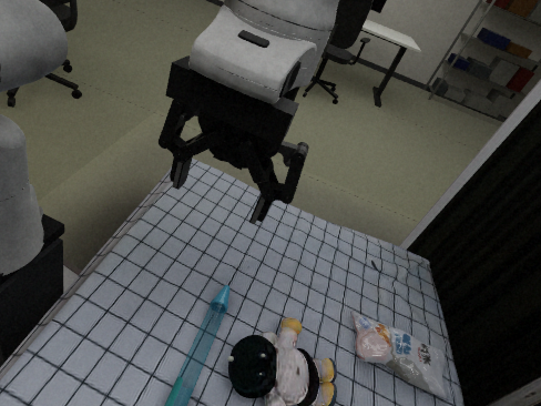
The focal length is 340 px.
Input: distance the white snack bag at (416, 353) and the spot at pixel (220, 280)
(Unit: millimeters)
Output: 394
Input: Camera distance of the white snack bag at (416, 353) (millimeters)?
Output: 685
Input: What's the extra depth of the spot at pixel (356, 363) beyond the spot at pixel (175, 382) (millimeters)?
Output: 145
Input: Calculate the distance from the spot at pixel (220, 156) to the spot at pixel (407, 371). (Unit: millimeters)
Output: 552
